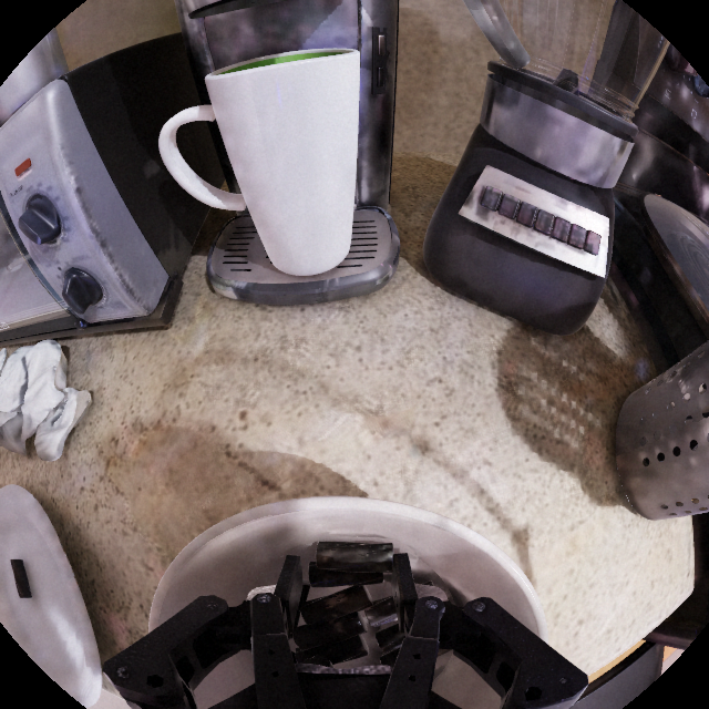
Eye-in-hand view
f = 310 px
Relative to the camera, the white mug at (265,104) sits at a depth of 10 centimeters.
Relative to the camera, the coffee maker drip tray at (255,261) sits at a depth of 23 centimeters.
Relative to the camera, the blender at (513,206) sits at a depth of 16 centimeters.
